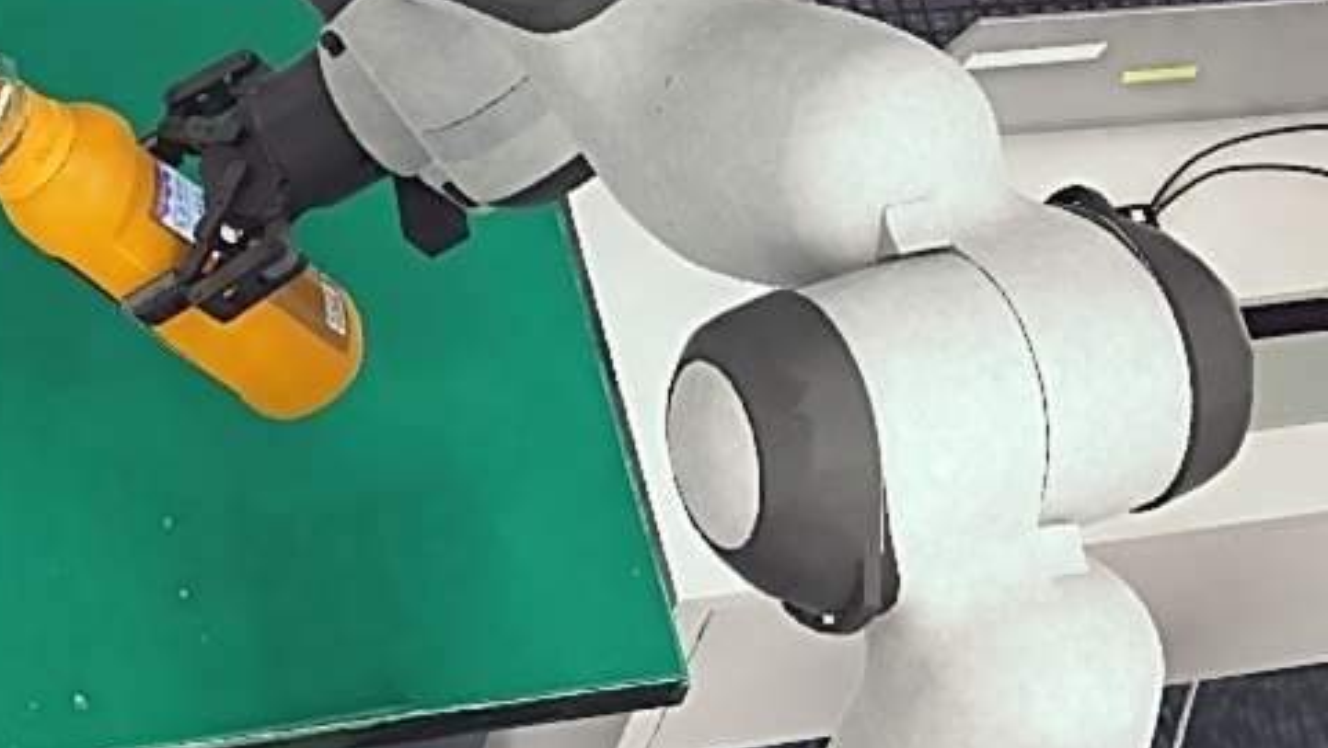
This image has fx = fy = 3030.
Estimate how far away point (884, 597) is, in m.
1.050
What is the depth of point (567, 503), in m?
1.806
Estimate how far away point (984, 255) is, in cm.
107.2
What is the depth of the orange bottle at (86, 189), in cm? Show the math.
Physical span ≈ 7.7 cm
Endpoints: (41, 250), (132, 129)
Apparent span = √((132 - 41)² + (250 - 129)²) = 151 px
Distance from the camera = focal length · physical span / apparent span = 3030 · 7.7 / 151 = 154.5 cm
